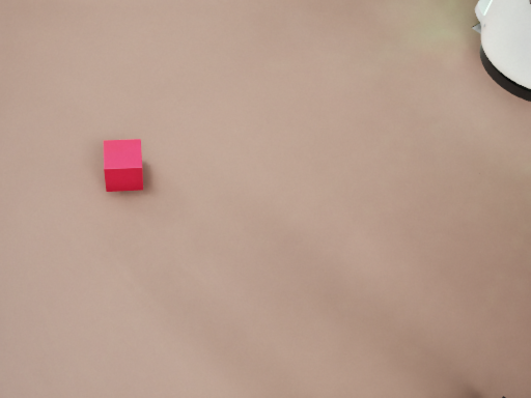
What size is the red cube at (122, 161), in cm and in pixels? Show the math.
Real size ≈ 4.8 cm
Opposite edges: (122, 139), (124, 190)
Size in the image = √((124 - 122)² + (190 - 139)²) = 51 px
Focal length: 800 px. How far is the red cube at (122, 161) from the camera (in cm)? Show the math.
Distance = focal length · real size / size in the image = 800 · 4.8 / 51 = 75.3 cm
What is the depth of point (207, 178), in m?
0.785
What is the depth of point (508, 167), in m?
0.832
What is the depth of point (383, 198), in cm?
79.2
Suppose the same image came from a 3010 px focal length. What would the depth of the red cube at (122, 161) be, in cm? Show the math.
Distance = focal length · real size / size in the image = 3010 · 4.8 / 51 = 283.3 cm
